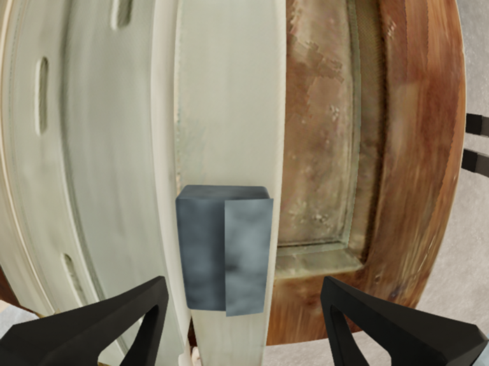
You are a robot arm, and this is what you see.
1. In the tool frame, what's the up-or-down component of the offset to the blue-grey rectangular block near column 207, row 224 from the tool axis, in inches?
Go 0.9 inches up.
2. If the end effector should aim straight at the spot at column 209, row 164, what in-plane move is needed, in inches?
Needs 0.8 inches to the left and 1.9 inches up to point at the spot at column 209, row 164.
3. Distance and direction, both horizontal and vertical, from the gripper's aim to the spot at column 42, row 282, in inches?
That's 9.1 inches to the left and 3.3 inches down.
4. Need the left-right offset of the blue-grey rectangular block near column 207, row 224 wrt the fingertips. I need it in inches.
Roughly 0.8 inches to the left for the blue-grey rectangular block near column 207, row 224.
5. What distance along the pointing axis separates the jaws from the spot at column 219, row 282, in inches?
That'd be 1.1 inches.
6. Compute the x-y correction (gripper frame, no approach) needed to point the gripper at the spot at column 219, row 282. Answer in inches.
The alignment correction needed for the spot at column 219, row 282 in the gripper frame is 0.6 inches to the left and 0.7 inches down.
